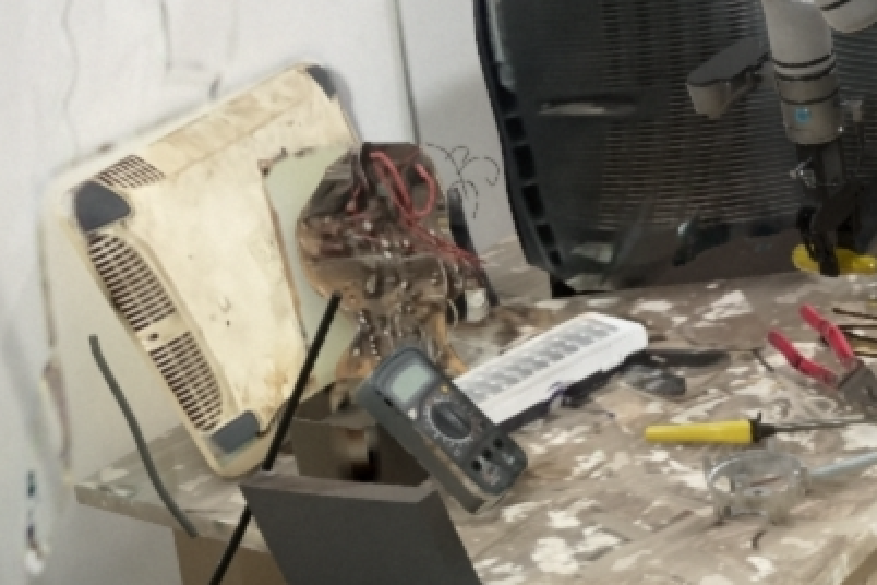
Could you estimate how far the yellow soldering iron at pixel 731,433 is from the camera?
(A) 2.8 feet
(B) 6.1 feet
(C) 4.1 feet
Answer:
(B) 6.1 feet
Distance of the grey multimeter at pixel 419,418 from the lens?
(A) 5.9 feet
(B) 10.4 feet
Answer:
(A) 5.9 feet
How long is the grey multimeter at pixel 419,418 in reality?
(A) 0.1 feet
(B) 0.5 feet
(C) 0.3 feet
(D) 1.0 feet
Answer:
(B) 0.5 feet
